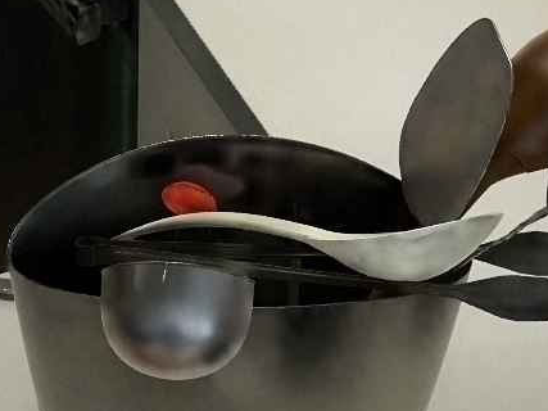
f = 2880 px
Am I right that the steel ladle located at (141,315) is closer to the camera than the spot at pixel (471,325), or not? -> Yes
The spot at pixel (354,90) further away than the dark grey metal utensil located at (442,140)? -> Yes
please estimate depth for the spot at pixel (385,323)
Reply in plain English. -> In camera coordinates, the spot at pixel (385,323) has a depth of 1.28 m.
